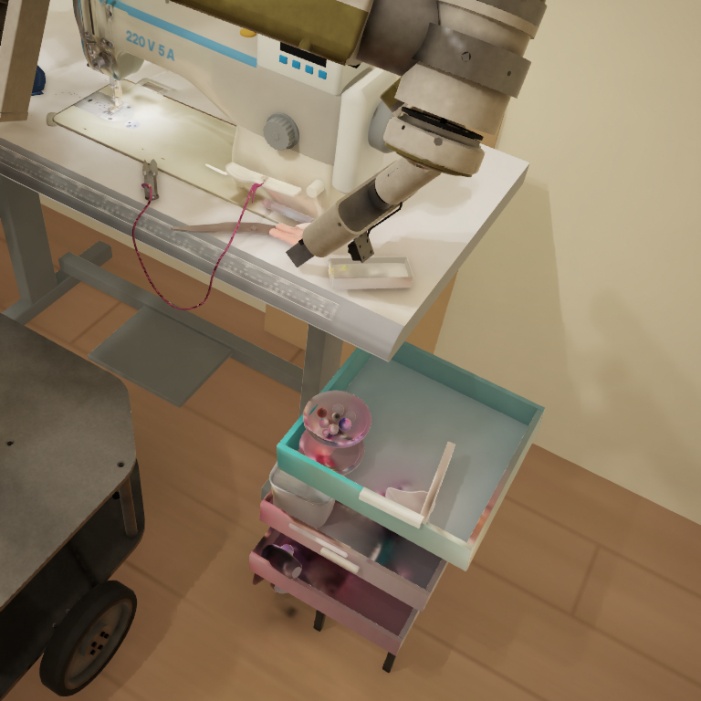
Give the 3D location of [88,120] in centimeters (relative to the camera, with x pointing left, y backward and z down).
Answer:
(43.0, -132.5, -37.9)

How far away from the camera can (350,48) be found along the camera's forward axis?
1.582 ft

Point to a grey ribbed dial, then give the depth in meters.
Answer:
(286, 137), 1.117 meters

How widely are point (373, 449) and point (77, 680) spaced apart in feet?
2.14

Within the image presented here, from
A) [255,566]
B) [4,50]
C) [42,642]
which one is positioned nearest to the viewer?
[4,50]

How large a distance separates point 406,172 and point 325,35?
44.0 cm

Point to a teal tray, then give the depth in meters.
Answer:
(444,469), 1.153 meters

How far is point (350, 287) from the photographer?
3.640 ft

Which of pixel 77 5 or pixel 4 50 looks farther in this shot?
pixel 77 5

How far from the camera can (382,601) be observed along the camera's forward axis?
142.9cm

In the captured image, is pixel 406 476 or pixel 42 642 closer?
pixel 406 476

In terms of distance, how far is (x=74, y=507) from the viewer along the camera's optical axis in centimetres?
123.5

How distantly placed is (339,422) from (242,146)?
1.417ft

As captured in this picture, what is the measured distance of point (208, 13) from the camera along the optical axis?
1.622 ft

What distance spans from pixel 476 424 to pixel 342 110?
20.98 inches

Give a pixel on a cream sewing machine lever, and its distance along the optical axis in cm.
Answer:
(252,175), 117.6 cm

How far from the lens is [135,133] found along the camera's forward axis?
1313 mm

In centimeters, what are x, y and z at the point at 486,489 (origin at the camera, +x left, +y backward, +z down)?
(-20.2, -120.3, 20.8)

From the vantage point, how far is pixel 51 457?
50.85 inches

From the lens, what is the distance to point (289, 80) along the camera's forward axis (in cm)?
108.1
